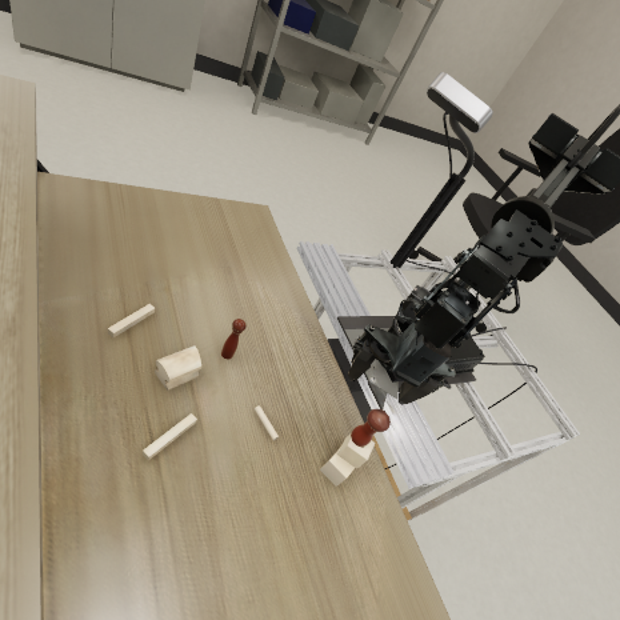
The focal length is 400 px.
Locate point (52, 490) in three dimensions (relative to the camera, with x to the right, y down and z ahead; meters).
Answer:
(-0.247, 0.173, 0.368)

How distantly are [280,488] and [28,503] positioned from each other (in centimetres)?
26.9

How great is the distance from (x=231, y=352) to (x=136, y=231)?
10.68 inches

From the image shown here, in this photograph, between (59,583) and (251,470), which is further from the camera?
(251,470)

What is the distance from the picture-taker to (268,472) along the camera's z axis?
1.520 ft

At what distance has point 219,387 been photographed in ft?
1.696

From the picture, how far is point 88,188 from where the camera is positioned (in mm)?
674

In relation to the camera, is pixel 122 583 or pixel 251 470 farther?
pixel 251 470

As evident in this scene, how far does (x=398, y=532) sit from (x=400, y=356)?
0.262 meters

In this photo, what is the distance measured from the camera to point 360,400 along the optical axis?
3.307 feet

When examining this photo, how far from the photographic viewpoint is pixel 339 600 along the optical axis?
0.397 metres

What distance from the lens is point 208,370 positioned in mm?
529

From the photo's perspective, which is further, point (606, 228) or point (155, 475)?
point (606, 228)

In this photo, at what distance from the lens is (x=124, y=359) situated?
49.1cm

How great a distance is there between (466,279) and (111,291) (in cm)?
45.8

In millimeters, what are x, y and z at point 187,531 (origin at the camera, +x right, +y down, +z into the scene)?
(-125, 226, 387)

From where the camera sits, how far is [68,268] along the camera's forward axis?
55.1 cm
